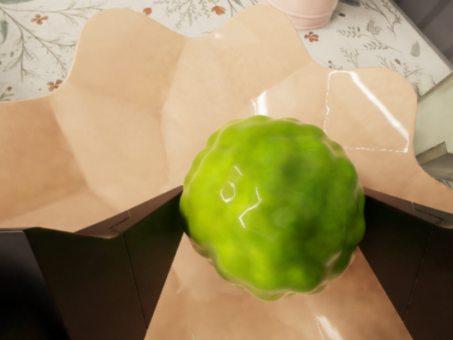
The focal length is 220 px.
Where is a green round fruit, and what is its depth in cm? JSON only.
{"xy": [309, 196], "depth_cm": 6.4}
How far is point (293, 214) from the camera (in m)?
0.062
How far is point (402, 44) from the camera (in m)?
0.262
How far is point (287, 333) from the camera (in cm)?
11.8
